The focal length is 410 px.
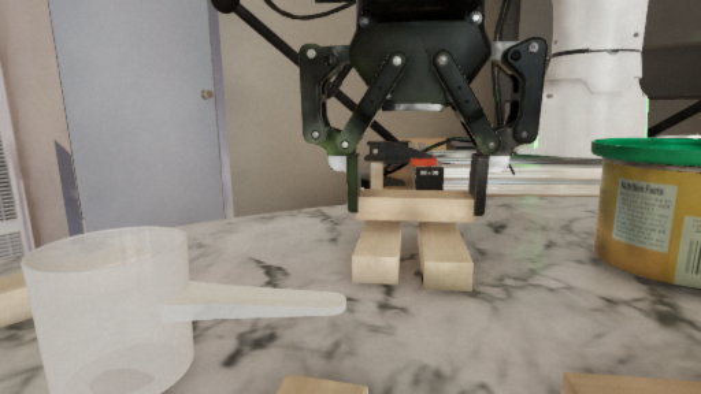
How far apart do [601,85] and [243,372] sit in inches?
22.54

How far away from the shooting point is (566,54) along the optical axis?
559 millimetres

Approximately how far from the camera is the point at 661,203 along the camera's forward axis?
20.7 centimetres

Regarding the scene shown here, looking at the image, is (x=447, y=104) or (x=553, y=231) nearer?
(x=447, y=104)

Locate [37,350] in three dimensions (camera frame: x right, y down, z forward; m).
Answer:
(-0.124, 0.061, 0.163)

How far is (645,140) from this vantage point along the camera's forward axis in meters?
0.269

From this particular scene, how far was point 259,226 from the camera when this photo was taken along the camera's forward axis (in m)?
0.332

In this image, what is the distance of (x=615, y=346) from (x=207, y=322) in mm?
169

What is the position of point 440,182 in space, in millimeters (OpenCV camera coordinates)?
(123, -20, 560)

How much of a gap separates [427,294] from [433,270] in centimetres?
1.3

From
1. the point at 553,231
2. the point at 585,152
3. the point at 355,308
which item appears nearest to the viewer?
the point at 355,308

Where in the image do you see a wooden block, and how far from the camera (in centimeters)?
[451,270], 20.7 centimeters

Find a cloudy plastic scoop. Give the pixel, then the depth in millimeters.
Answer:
[107,294], 118 millimeters

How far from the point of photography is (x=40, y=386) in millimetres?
142

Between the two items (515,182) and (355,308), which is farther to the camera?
(515,182)

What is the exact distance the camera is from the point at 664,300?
0.197 meters

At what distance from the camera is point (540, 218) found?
344mm

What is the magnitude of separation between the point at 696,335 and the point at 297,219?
26.4cm

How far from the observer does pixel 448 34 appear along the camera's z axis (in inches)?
9.11
